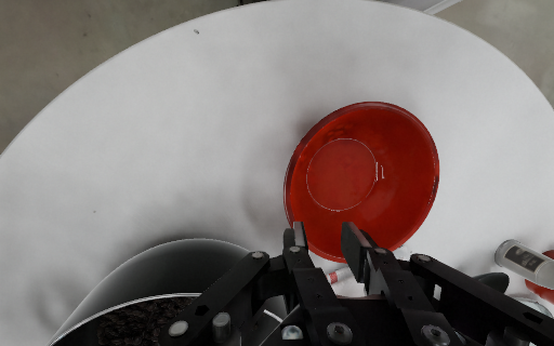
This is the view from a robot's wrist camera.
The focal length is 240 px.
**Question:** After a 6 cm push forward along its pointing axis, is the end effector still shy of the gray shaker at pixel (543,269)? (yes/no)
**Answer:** Yes

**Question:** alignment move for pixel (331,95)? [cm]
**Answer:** right: 2.8, up: 10.4

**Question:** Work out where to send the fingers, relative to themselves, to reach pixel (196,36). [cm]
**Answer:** left: 10.7, up: 15.5, forward: 9.4

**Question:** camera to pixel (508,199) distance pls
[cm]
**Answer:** 34.7

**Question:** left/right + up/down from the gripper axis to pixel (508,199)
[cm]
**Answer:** right: 29.6, down: 3.2

